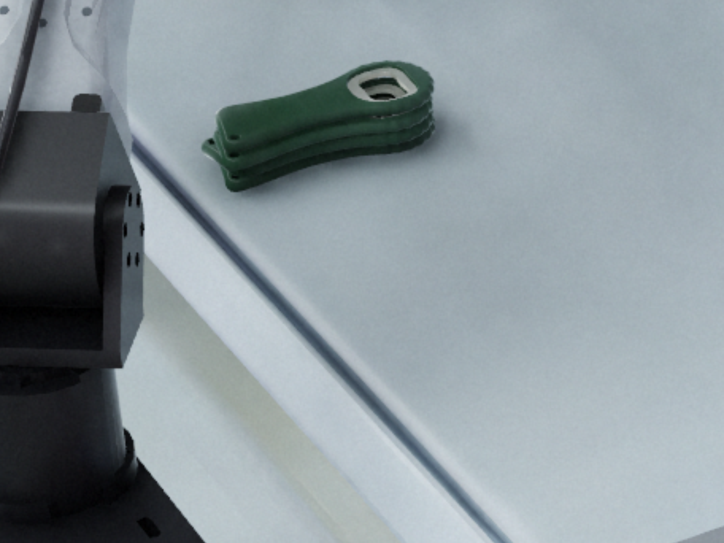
1. Find which of the green bottle opener seen at column 324, row 157 and pixel column 59, row 7 lies farther from the camera.
[1] pixel column 59, row 7 [2] the green bottle opener seen at column 324, row 157
[2]
2. Need depth of pixel column 472, row 437 from the camera.
[1] 0.90 m [2] 0.50 m [3] 2.94 m [4] 1.63 m
[4]
3. In this picture, how far from the camera is pixel column 435, row 157?
[1] 1.28 m [2] 1.83 m [3] 0.89 m
[2]
